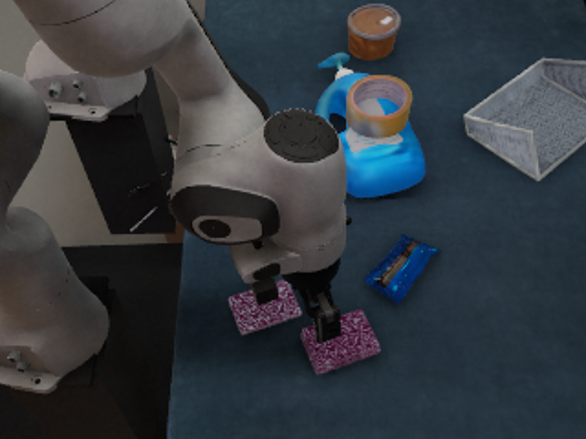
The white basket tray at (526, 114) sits 120.8cm from the camera.
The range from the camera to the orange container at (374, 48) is 127.8cm.
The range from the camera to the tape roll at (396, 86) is 110.5cm.
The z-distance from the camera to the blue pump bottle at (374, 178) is 106.0cm.
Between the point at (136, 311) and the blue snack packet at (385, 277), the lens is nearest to the blue snack packet at (385, 277).
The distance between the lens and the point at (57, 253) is 83.3cm.
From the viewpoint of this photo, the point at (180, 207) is 69.3cm away.
